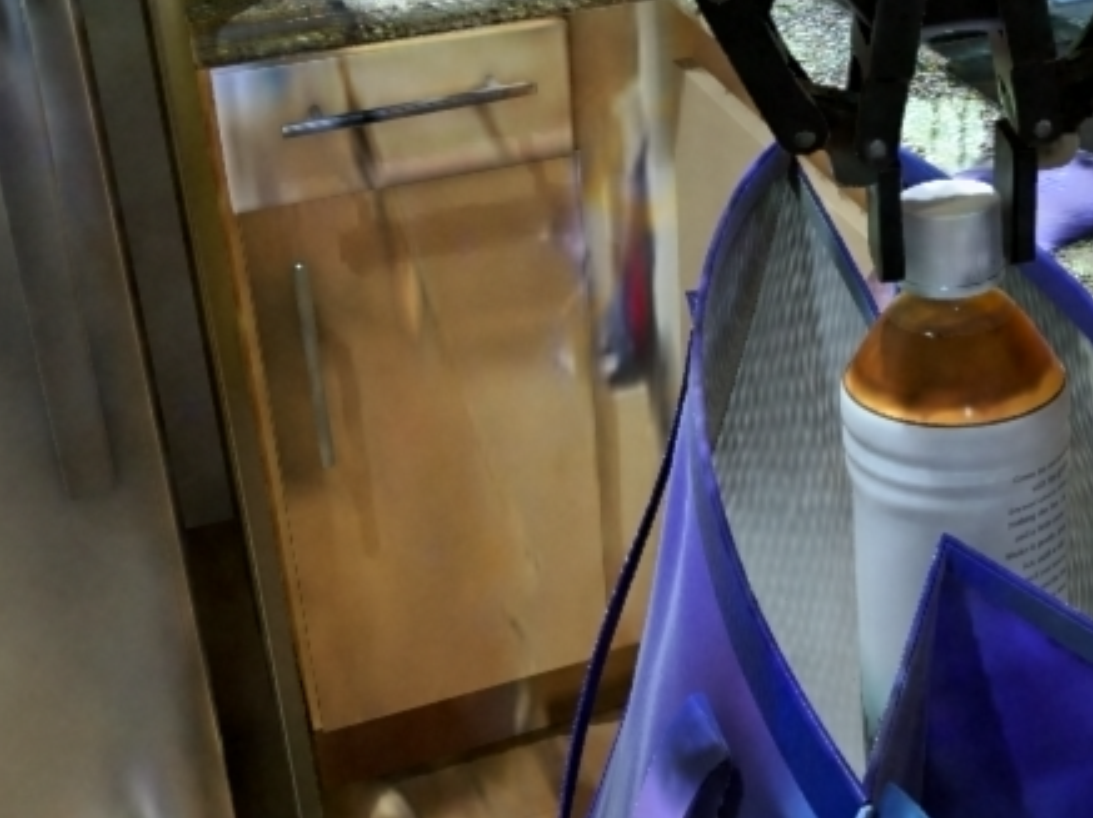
The door seen at (476, 331): how wide?
Maybe 0.29 m.
